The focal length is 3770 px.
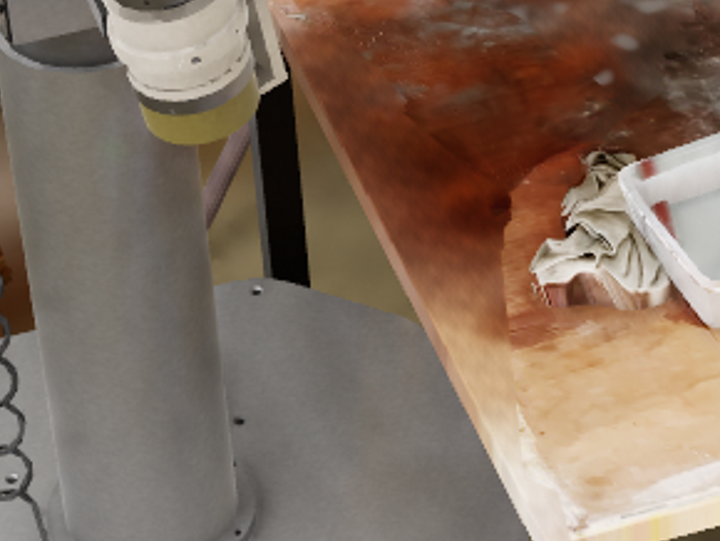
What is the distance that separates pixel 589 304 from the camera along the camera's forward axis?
3.08m

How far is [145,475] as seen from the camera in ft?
10.86

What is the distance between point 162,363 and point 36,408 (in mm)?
367

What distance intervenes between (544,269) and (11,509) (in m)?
0.65

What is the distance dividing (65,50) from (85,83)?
0.100 feet

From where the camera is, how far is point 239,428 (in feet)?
11.59

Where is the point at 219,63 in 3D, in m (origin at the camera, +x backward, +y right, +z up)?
(-2.616, -0.097, 0.143)

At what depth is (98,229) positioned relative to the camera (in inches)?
122.98

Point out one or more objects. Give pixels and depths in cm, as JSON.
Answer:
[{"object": "grey wiping rag", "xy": [599, 266], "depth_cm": 305.4}]

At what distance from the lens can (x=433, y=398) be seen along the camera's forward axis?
3547mm

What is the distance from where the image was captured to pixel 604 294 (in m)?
3.06

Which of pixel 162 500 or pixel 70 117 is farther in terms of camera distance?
pixel 162 500

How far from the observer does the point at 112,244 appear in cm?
313.5

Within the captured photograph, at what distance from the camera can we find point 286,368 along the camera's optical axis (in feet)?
11.78

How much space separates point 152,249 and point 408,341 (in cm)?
51.5

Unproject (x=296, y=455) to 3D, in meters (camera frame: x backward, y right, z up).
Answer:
(-3.500, -0.059, -0.171)

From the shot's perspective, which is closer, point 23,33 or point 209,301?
point 23,33
